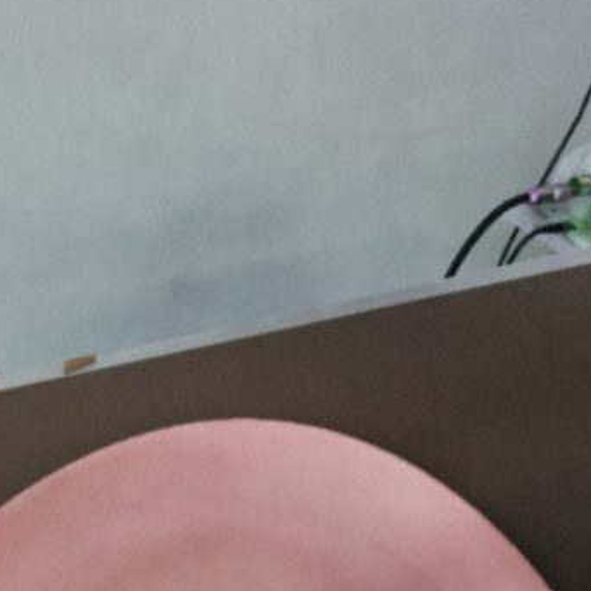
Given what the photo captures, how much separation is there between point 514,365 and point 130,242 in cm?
73.6

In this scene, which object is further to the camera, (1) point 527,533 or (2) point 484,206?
(2) point 484,206

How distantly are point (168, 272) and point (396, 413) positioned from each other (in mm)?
751

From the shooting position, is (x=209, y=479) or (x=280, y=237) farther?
(x=280, y=237)

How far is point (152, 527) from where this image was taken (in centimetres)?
17.9

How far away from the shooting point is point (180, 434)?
0.191 metres

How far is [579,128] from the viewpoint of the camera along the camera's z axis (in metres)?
1.057

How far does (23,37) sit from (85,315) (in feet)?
1.439

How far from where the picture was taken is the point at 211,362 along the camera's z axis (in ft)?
0.864

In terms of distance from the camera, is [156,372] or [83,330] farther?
[83,330]

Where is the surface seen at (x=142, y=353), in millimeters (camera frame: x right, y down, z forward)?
(-82, 32, 273)

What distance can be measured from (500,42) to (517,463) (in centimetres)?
87.8

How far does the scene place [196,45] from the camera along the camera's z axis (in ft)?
2.460

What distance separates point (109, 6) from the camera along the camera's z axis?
0.691 metres

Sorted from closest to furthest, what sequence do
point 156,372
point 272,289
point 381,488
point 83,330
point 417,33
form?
point 381,488 → point 156,372 → point 417,33 → point 83,330 → point 272,289

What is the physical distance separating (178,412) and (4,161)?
67.1 centimetres

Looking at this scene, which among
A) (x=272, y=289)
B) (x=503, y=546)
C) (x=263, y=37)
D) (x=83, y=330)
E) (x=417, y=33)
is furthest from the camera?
(x=272, y=289)

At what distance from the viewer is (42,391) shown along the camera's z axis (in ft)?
0.810

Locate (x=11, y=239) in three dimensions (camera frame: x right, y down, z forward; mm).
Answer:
(-444, -85, 805)

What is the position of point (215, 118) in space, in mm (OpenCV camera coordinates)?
(-124, -268, 811)

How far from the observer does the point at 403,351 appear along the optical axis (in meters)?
0.268

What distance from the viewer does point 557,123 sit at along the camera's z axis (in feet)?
3.387

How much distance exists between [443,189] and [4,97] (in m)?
0.752
